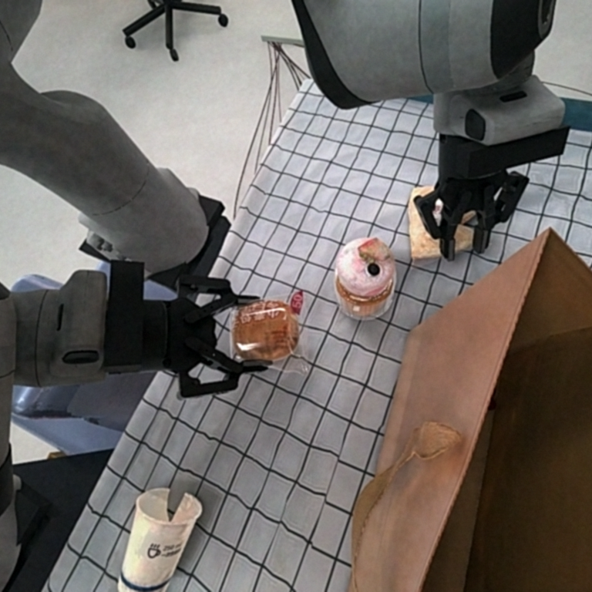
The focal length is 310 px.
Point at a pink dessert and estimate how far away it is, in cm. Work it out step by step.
Pixel: (371, 259)
Edge pixels: (336, 266), (395, 266)
Apparent size = 395 - 336 = 59 px
Actual size: about 7.0 cm
Depth = focal length * actual size / apparent size = 310 * 7.0 / 59 = 36.8 cm
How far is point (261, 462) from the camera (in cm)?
40.9
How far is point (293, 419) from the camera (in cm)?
42.2
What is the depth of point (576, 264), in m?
0.182
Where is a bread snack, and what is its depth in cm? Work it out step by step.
Pixel: (262, 325)
Edge pixels: (230, 335), (308, 333)
Apparent size = sqrt((308 - 230)^2 + (335 - 333)^2) = 78 px
Actual size: about 9.4 cm
Depth = focal length * actual size / apparent size = 310 * 9.4 / 78 = 37.4 cm
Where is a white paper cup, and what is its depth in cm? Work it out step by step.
Pixel: (159, 549)
Edge pixels: (129, 536), (183, 548)
Apparent size = sqrt((183 - 129)^2 + (548 - 536)^2) = 55 px
Actual size: about 6.0 cm
Depth = focal length * actual size / apparent size = 310 * 6.0 / 55 = 33.8 cm
